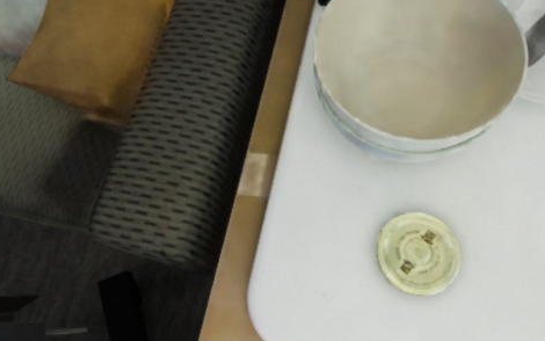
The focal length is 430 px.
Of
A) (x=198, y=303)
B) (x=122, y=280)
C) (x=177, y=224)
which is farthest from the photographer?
(x=198, y=303)

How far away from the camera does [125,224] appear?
435 millimetres

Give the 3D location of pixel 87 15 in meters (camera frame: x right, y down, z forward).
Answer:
(-0.257, -0.217, 0.598)

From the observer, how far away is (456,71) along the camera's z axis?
354mm

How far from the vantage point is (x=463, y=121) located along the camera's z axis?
1.081 feet

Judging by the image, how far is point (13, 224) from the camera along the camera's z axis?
3.722ft

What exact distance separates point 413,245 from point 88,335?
0.93m

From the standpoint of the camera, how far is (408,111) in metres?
0.35

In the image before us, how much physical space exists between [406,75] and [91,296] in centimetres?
96.3

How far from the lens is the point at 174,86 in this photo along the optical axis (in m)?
0.48

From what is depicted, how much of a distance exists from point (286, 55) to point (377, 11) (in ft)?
0.44

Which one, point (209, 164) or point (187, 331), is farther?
point (187, 331)

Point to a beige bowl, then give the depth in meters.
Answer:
(431,80), 0.362 meters

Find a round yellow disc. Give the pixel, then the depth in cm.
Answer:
[409,262], 33.3 cm

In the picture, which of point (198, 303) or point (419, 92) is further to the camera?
point (198, 303)

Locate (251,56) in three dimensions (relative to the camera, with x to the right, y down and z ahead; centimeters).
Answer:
(-2.6, -14.1, 52.2)

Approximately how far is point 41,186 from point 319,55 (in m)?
0.52

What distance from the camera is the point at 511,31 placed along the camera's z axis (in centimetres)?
29.9

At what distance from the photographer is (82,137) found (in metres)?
0.67
